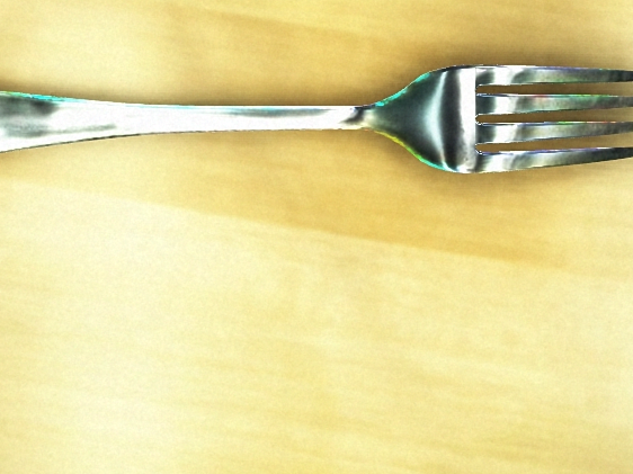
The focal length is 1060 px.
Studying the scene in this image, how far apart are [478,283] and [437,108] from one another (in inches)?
1.99

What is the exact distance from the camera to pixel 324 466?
0.289 meters

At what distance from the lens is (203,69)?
0.271 metres

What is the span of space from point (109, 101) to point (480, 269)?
4.18 inches

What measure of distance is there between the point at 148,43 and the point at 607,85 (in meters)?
0.119

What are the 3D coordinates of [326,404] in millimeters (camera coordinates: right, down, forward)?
(3, 45, 286)

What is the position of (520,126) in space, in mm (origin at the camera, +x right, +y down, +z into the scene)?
(50, -27, 255)

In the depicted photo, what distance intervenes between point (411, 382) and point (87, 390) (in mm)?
87

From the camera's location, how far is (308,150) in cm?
27.4

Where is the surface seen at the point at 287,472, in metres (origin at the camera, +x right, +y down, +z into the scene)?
(-0.008, 0.063, 0.289)

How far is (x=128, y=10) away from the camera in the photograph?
0.884ft

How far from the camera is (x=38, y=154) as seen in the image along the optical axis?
27.6 centimetres

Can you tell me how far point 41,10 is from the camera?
27.0 centimetres

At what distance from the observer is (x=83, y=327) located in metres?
0.284

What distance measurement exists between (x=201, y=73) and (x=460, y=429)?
116 millimetres

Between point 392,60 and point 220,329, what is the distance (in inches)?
3.31

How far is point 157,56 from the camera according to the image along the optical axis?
0.890 feet

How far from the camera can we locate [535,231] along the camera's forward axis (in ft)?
0.907
